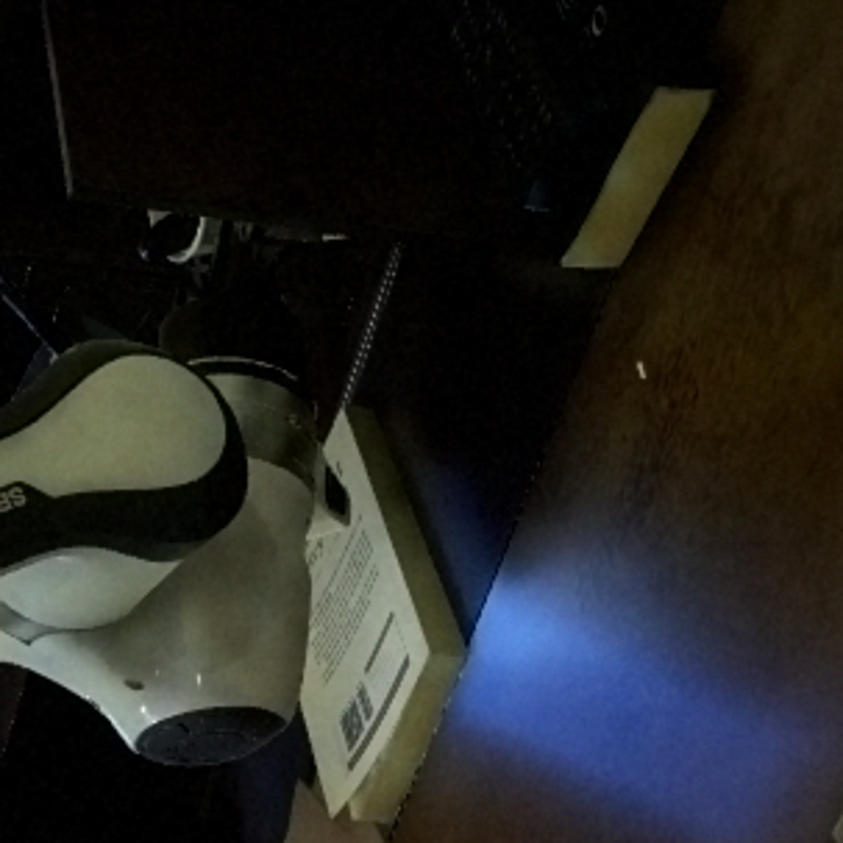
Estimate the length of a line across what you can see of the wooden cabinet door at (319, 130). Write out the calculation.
True span ≈ 22.4 cm
Edge pixels: (53, 82), (480, 159)
Apparent span = √((480 − 53)² + (159 − 82)²) = 434 px
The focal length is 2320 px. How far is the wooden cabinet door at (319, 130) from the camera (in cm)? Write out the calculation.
Distance from the camera = focal length × true span ÷ apparent span = 2320 × 22.4 ÷ 434 = 119.7 cm
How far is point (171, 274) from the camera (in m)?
1.289
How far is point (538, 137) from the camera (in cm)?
103.9
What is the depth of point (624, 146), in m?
1.017
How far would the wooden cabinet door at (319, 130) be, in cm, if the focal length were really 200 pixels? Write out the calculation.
Distance from the camera = focal length × true span ÷ apparent span = 200 × 22.4 ÷ 434 = 10.3 cm
